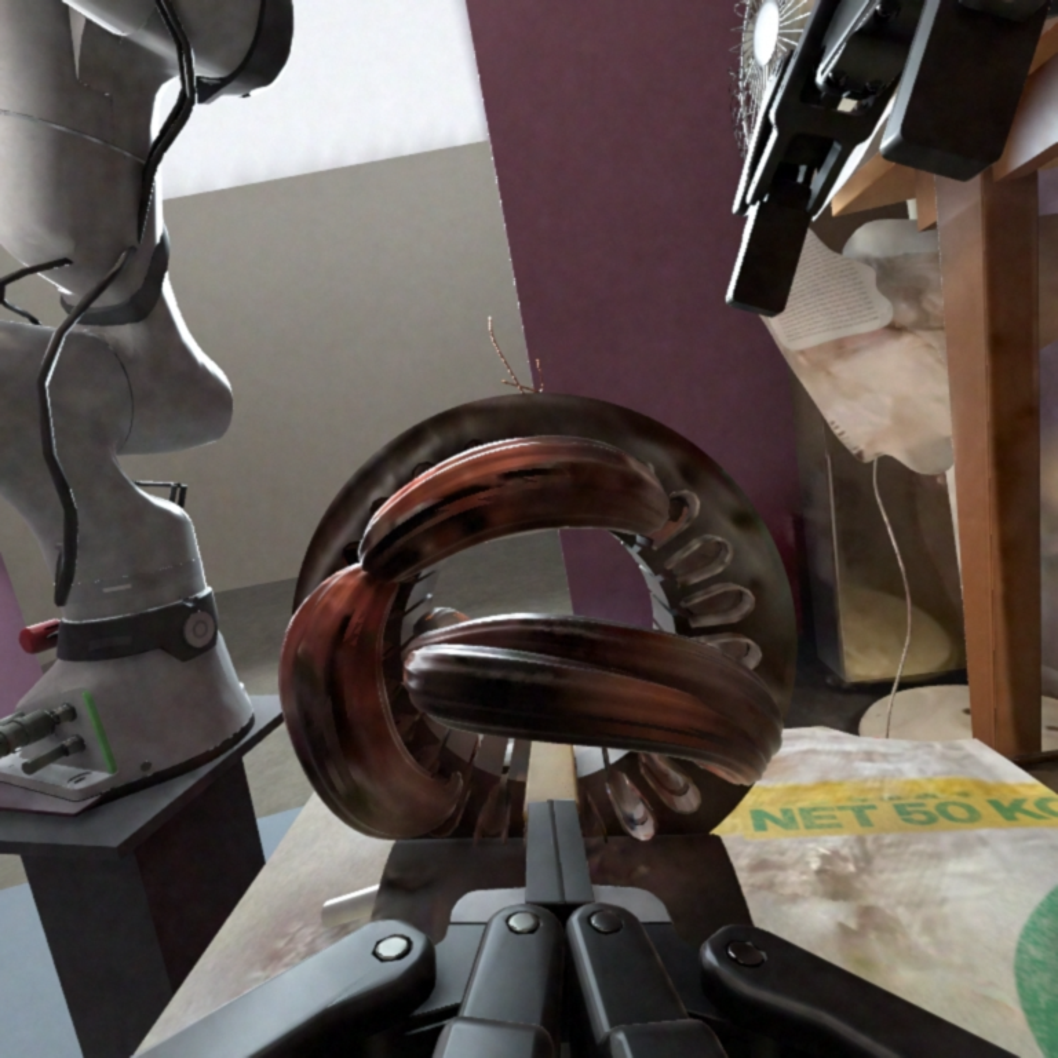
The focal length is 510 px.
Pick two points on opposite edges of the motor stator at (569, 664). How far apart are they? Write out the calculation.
Real span ≈ 13.1 cm
Opposite edges: (325, 513), (758, 781)
Span in pixels = √((758 − 325)² + (781 − 513)²) = 509 px
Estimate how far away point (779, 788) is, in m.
0.372
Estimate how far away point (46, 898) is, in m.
0.472
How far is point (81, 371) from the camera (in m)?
0.406
